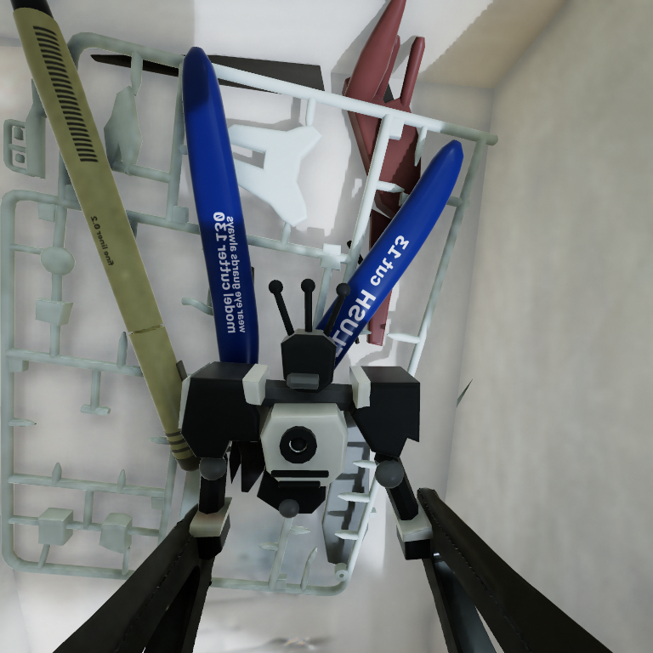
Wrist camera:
**Question:** To get my fingers lined up with the white parts runner @ (53,519), which way and how far do I move sideways? Tell me briefly.
**Answer:** Around 3.7 in left.

**Question:** Is the blue nippers @ (203,136) on the gripper's right or left side? Tell me briefly.
**Answer:** The blue nippers @ (203,136)? left.

**Question:** in gripper frame, up/down to the blue nippers @ (203,136)? Answer in a sentence.
**Answer:** That's 4.1 in up, gripper frame.

**Question:** Which direction along each gripper axis, and how far, to get the fingertips on the olive pen @ (105,194)? Answer in a sentence.
**Answer:** Go 2.2 in left, 3.6 in up and 1.0 in forward.

**Question:** Along the approach axis only, how far from the fingertips to the blue nippers @ (203,136)? Tell me briefly.
**Answer:** Looks like 1.1 in.

**Question:** Which way, up or down in the wrist camera picture, should the jaws move so they point straight at the white parts runner @ (53,519)? Answer in a sentence.
**Answer:** Head down to aim at the white parts runner @ (53,519).

